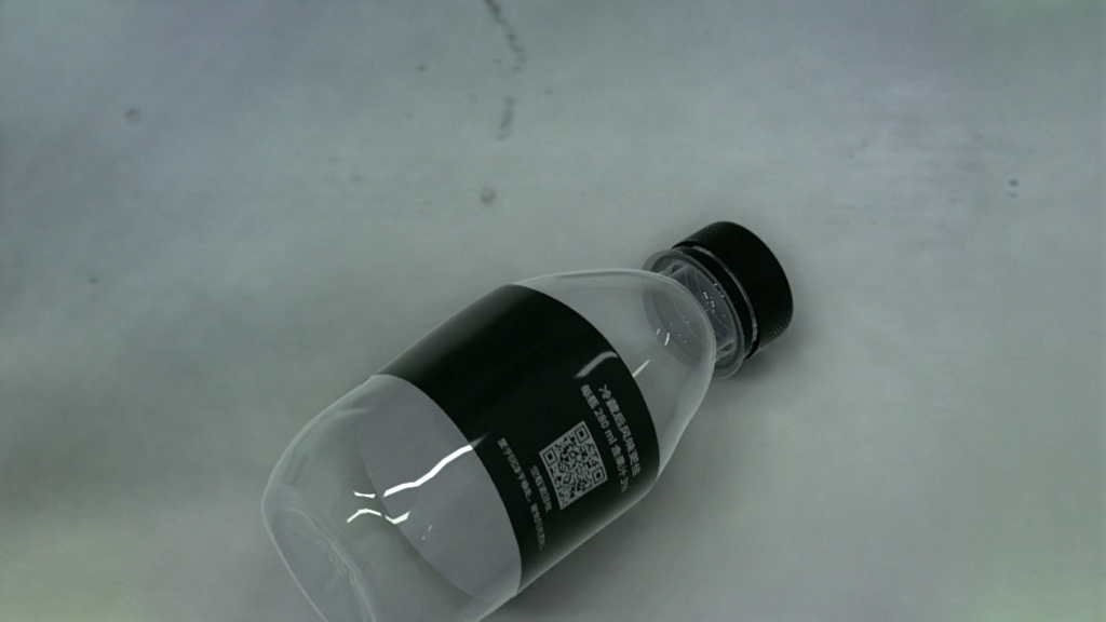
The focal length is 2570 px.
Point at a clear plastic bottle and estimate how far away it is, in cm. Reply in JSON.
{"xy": [461, 517], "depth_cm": 55.4}
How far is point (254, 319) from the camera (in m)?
0.640
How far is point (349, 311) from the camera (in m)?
0.642
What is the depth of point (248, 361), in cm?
63.6
